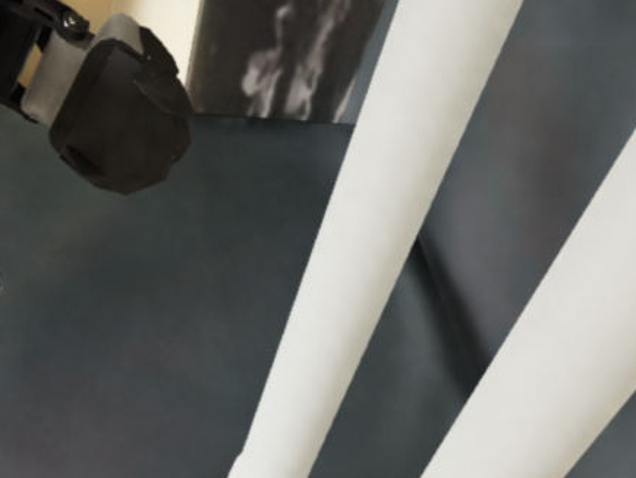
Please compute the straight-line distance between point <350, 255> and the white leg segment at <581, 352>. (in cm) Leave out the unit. 10.1
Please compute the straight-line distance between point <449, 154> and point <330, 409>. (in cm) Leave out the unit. 11.5
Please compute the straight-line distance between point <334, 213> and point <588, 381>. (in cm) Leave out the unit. 10.4
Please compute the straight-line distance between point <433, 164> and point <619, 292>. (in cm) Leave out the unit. 8.7
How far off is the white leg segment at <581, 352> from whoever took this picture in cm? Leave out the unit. 16.8
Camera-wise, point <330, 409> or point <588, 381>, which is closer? point <588, 381>
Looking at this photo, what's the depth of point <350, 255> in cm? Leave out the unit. 26.1
